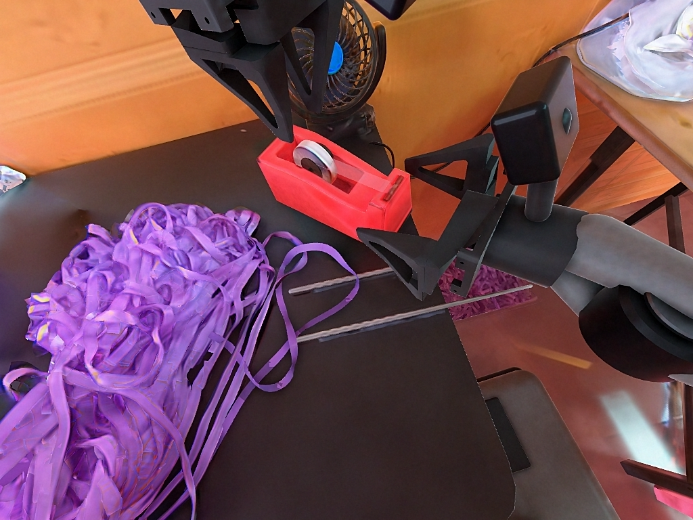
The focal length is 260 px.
The point at (514, 382) or the point at (318, 147): which one is nearer the camera?
1: the point at (318, 147)
2: the point at (514, 382)
1

The point at (519, 255) or the thin rod at (291, 291): which one is nearer the camera?
1: the point at (519, 255)
2: the thin rod at (291, 291)
1

The point at (565, 451) or the point at (441, 179): which one is nearer the camera?
1: the point at (441, 179)
2: the point at (565, 451)
1

The point at (546, 76) or the point at (118, 406): which one is nearer the camera?
1: the point at (118, 406)
2: the point at (546, 76)
2

How far off is the thin rod at (291, 291) from the point at (546, 76)?
1: 118 mm
2: 235 mm
2

Kindly provide the distance between the point at (514, 382) and the point at (441, 179).
1: 1206 mm
2: 388 mm
3: 684 mm
4: 220 mm
3

